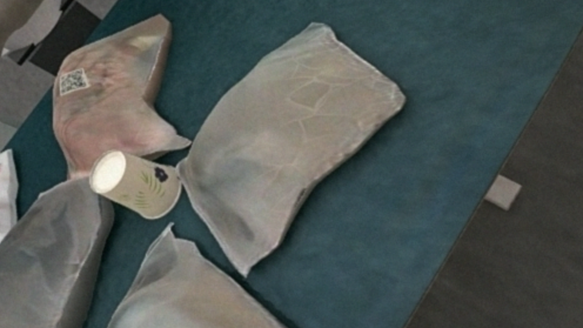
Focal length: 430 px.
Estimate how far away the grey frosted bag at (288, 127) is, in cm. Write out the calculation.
Actual size ≈ 26.2 cm
Edges: (204, 222), (355, 54)
Apparent size = √((355 - 204)² + (222 - 54)²) = 226 px
Distance from the camera = focal length · actual size / apparent size = 430 · 26.2 / 226 = 49.8 cm
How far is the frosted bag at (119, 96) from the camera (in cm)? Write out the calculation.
Actual size ≈ 15.1 cm
Edges: (53, 112), (161, 86)
Apparent size = √((161 - 53)² + (112 - 86)²) = 111 px
Distance from the camera = focal length · actual size / apparent size = 430 · 15.1 / 111 = 58.5 cm
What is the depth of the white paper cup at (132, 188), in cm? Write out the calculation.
Actual size ≈ 5.9 cm
Edges: (124, 205), (147, 160)
Apparent size = √((147 - 124)² + (205 - 160)²) = 51 px
Distance from the camera = focal length · actual size / apparent size = 430 · 5.9 / 51 = 49.7 cm
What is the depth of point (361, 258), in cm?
43.5
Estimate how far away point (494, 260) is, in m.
1.068
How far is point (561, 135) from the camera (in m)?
1.115
